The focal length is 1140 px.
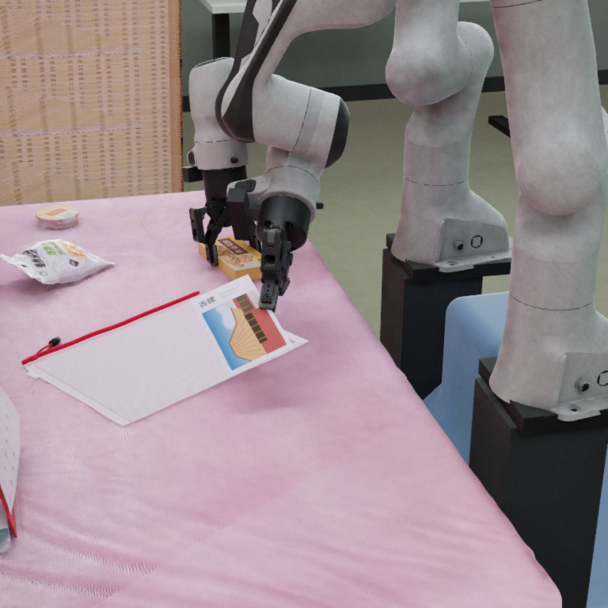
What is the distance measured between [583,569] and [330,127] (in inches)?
28.25

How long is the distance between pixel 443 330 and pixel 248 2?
0.649 metres

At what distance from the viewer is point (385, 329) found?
2.080 metres

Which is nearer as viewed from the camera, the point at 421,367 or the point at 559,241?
the point at 559,241

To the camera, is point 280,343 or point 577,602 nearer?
point 280,343

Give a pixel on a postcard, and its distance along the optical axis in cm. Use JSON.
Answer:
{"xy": [230, 309], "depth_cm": 156.6}

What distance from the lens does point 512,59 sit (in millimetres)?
1342

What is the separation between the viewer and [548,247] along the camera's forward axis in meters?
1.419

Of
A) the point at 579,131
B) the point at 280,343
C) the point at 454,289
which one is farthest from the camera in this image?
the point at 454,289

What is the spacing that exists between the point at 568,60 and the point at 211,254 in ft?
2.643

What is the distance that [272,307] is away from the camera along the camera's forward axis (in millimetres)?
1555

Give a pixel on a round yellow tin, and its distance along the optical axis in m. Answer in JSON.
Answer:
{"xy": [56, 222], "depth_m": 2.122}

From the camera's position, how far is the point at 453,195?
1.901m

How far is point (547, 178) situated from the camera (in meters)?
1.302

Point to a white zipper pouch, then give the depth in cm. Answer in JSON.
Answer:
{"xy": [100, 362], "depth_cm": 163.9}

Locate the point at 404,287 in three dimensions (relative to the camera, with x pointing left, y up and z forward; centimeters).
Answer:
(-17.2, 2.8, 193.6)

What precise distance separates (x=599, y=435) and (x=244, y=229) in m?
0.578

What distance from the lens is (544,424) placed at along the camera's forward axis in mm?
1473

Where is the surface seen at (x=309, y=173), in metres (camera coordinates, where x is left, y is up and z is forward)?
(-0.009, 0.189, 1.653)

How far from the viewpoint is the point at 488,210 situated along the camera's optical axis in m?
1.945
